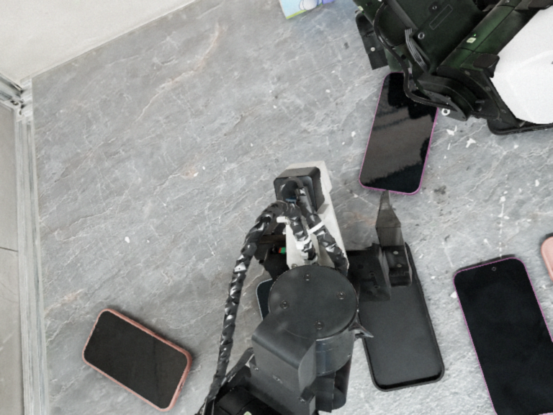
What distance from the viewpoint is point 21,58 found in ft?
2.768

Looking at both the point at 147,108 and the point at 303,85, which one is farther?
the point at 147,108

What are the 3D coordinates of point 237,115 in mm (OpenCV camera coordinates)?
(-52, -123, 686)

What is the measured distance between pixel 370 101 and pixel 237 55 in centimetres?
20.7

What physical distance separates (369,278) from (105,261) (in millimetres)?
413

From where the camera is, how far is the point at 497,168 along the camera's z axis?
0.551 meters

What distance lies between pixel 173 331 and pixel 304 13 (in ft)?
1.483

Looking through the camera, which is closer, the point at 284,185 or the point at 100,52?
the point at 284,185

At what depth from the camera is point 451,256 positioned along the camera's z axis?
544mm

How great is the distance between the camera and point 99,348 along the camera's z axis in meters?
0.658

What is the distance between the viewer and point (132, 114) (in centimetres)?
75.3

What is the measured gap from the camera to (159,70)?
75.6cm

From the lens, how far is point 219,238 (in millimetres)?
649

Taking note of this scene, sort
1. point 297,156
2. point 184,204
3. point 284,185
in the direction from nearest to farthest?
point 284,185
point 297,156
point 184,204

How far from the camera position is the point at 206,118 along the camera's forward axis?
0.704m

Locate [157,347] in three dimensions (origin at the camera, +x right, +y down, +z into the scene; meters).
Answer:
(-0.147, 0.172, 0.629)

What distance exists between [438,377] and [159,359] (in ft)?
1.069
